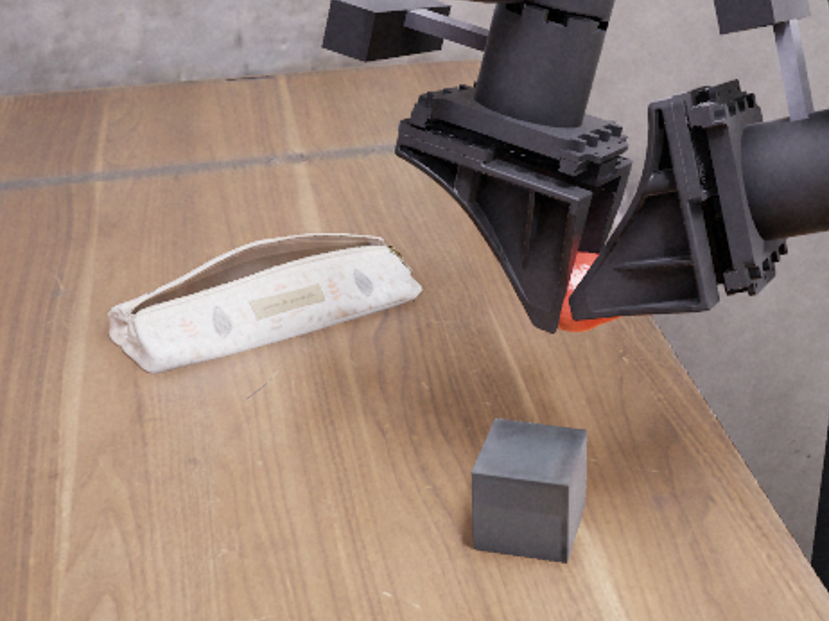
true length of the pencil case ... 21.2 cm.
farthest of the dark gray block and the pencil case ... The pencil case.
